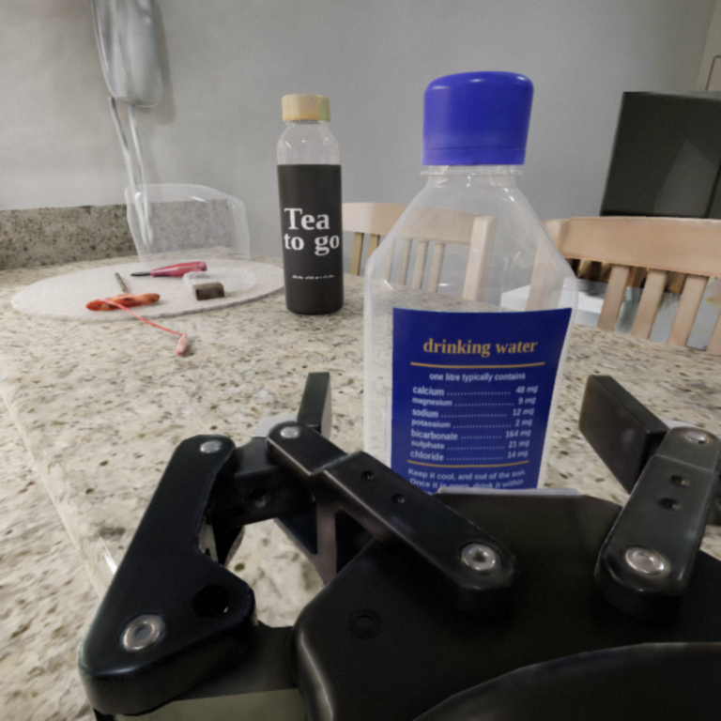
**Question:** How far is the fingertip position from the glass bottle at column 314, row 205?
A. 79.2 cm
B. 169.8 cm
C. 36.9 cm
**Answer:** C

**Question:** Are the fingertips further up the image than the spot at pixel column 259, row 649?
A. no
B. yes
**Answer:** B

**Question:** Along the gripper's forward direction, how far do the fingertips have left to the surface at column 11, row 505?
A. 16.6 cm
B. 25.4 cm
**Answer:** A

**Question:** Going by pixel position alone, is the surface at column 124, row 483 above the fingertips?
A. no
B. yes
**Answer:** A

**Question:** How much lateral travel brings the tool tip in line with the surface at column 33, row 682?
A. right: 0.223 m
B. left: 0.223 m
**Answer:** B

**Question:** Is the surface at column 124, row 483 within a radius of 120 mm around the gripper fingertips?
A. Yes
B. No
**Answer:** B

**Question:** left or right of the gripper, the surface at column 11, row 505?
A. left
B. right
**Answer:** A

